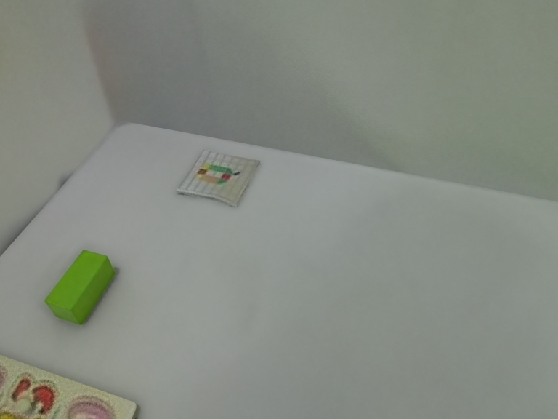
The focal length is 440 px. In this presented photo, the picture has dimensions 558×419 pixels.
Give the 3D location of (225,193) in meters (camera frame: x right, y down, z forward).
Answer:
(-0.064, -0.019, 0.513)

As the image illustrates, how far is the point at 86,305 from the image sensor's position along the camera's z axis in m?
0.395

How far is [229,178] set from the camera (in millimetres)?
531

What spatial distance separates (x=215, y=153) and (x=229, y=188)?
67 mm

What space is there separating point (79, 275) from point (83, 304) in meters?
0.028

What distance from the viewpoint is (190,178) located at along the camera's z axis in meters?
0.528

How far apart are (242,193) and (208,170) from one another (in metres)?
0.062

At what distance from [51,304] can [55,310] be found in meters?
0.012

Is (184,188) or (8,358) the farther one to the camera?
(184,188)

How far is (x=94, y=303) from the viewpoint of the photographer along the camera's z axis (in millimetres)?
408

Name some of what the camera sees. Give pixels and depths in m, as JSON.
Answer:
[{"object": "green rectangular block", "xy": [85, 282], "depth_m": 0.392}, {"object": "small picture card", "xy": [205, 178], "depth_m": 0.531}]

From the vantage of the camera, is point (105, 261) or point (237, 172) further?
point (237, 172)

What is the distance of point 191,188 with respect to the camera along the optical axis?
0.518 metres

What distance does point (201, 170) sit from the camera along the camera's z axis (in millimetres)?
539

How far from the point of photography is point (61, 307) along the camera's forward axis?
376 millimetres

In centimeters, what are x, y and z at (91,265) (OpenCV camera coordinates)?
(-17.9, 5.3, 40.6)

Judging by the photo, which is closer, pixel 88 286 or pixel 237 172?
pixel 88 286

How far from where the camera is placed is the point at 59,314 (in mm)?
391
